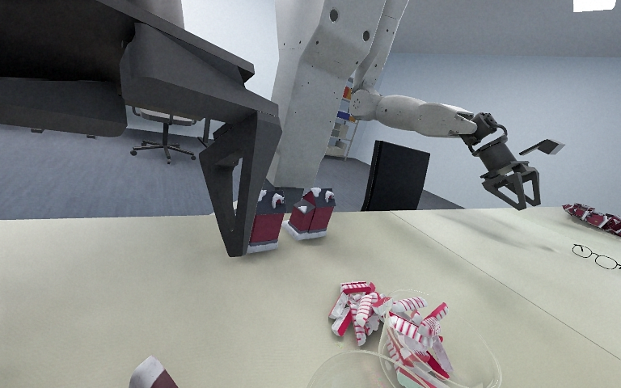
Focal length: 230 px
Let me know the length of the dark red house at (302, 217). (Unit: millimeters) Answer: About 137 millimeters
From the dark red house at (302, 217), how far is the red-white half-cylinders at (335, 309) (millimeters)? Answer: About 195 millimeters
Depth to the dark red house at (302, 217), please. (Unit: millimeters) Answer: About 477 millimeters
